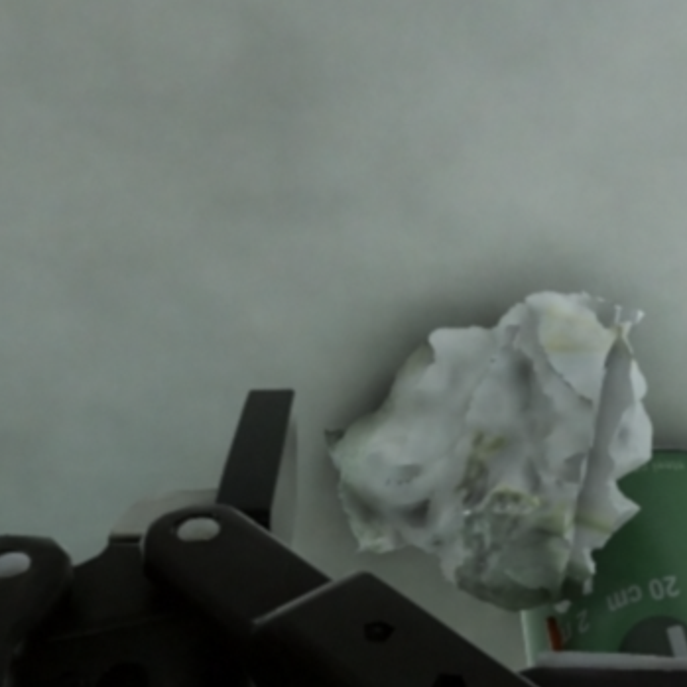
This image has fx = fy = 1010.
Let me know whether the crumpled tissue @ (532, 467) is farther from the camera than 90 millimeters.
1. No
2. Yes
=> 2
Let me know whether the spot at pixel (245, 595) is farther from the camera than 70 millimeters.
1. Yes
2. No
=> 1
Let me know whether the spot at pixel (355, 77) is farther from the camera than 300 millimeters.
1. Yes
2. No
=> 2
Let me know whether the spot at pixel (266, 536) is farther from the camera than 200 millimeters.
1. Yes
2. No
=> 2
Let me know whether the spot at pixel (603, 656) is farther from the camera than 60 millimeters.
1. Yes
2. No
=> 1
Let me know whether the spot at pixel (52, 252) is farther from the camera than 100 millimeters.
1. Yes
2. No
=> 1
